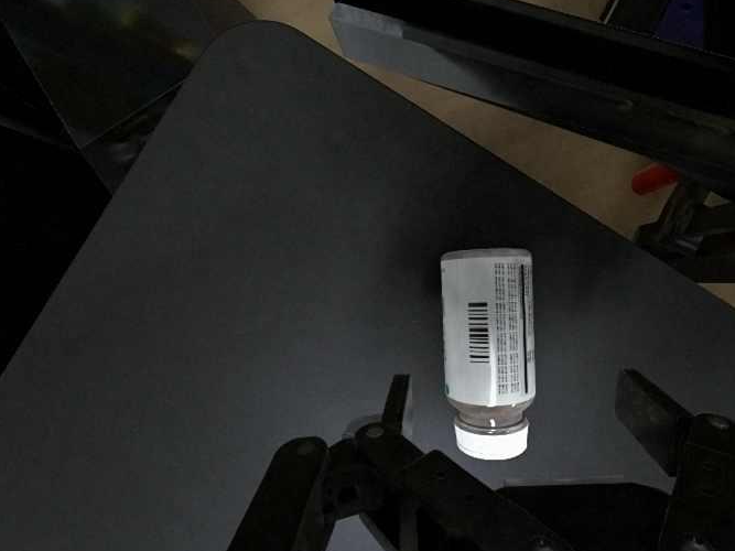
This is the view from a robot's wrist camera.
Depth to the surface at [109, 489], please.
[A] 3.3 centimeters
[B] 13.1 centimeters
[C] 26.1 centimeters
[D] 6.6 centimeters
[C]
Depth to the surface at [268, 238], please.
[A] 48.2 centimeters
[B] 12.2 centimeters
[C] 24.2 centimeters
[C]
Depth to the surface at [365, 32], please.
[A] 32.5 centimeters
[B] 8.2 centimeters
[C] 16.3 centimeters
[C]
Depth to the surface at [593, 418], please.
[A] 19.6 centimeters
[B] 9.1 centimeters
[A]
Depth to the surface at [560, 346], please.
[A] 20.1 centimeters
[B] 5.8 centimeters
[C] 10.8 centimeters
[A]
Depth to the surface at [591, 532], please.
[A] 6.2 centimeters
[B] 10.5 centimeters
[A]
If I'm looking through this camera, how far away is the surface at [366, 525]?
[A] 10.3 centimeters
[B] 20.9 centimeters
[A]
